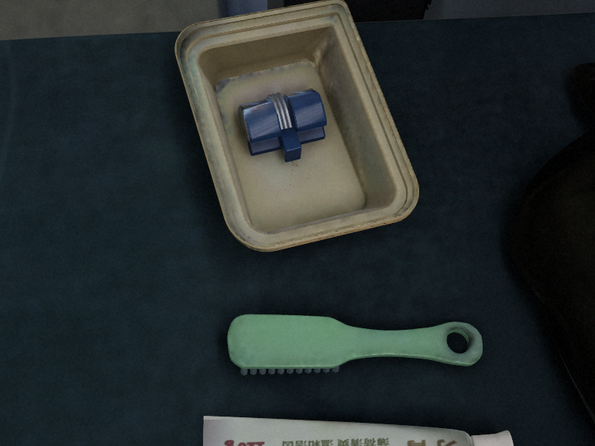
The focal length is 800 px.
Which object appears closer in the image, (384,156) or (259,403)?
(259,403)

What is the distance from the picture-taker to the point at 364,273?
543 millimetres

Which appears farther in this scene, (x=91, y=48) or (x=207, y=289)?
(x=91, y=48)

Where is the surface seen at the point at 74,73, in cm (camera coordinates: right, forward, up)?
(-16.8, 60.6, 11.3)

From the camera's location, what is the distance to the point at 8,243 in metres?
0.54

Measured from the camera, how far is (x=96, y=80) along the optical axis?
60.4cm

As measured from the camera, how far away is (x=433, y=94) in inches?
24.04

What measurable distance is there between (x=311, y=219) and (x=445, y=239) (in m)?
0.10

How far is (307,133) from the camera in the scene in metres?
0.58

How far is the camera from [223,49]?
1.881ft

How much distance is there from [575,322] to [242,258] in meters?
0.22

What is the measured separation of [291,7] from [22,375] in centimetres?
31.2

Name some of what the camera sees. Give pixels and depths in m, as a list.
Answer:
- beige food container (235, 53): 0.584 m
- mint green brush (263, 337): 0.496 m

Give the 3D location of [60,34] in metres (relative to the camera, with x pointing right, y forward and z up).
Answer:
(-0.456, 1.546, 0.363)

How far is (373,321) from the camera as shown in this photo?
52.8 cm

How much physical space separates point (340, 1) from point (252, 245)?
0.20 meters

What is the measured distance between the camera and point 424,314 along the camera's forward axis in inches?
20.92

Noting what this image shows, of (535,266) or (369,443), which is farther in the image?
(535,266)
